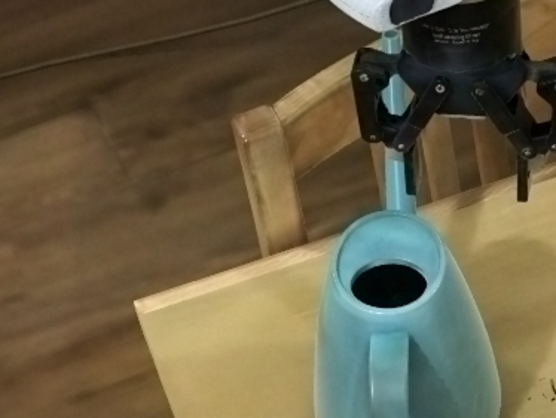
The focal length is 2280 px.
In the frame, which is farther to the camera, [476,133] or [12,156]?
[12,156]

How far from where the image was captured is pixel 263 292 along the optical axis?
1778 mm

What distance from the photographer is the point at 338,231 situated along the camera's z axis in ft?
9.200

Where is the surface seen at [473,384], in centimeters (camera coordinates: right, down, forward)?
(13.7, 12.3, 159.5)

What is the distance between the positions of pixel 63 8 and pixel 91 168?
319 millimetres

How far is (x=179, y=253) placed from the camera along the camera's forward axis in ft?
9.233

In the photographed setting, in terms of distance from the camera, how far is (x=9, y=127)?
3.006 metres

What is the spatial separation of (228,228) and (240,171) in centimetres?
9.6

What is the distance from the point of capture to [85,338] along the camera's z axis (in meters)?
2.742

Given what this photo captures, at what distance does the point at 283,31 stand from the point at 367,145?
0.251 m

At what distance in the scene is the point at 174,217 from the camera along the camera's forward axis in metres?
2.856

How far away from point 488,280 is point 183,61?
134.7 cm

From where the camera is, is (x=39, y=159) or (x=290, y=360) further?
(x=39, y=159)

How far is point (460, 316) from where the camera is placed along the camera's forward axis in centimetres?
156.5

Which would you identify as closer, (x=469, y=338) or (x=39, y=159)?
(x=469, y=338)

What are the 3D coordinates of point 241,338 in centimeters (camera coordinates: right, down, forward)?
(-2.8, 9.9, 174.9)

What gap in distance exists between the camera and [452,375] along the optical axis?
157.3cm
